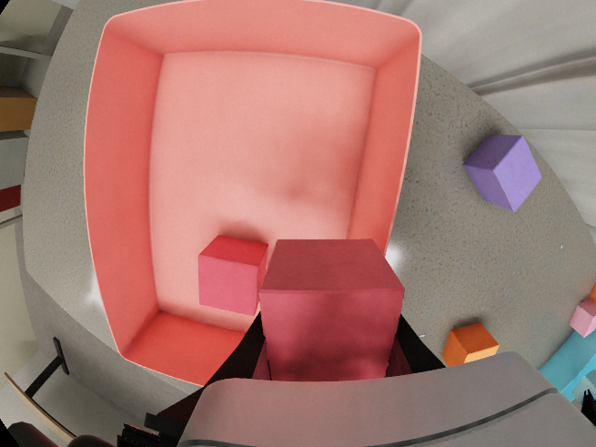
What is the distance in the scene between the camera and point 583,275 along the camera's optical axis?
0.271 meters

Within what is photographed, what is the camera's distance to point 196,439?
1.5 centimetres

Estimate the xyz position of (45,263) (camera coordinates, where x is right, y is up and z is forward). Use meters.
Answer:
(-0.479, -0.079, 0.313)

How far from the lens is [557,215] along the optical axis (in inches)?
9.56

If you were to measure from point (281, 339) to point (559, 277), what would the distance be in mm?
499

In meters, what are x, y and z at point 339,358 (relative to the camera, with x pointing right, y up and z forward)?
(0.017, -0.058, 0.098)

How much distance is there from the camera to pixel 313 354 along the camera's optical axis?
0.098 m

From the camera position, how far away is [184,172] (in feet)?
0.821

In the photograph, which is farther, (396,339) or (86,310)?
(86,310)

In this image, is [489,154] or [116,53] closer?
[116,53]

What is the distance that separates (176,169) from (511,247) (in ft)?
1.412

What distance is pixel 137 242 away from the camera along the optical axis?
9.82 inches

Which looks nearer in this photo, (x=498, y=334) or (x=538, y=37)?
(x=538, y=37)

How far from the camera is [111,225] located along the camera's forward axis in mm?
203

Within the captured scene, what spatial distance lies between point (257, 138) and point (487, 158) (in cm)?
23.1

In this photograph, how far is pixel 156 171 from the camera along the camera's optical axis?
251 mm

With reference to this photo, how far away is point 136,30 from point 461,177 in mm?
361

